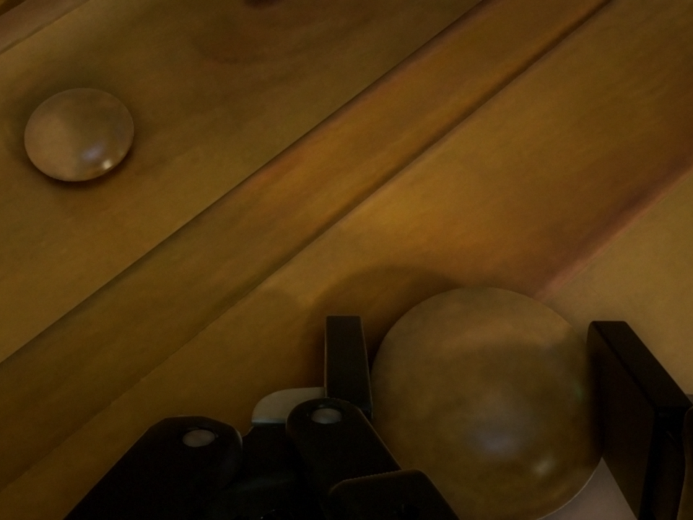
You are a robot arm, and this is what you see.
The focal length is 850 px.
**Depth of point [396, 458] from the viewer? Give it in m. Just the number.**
0.154

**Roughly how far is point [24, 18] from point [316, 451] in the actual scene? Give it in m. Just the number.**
0.360

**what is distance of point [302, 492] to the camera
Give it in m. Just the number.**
0.120

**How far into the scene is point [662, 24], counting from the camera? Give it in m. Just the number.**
0.216

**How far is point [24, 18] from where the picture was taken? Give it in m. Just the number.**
0.409

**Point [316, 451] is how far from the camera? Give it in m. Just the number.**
0.114

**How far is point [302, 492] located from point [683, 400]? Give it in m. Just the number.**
0.063

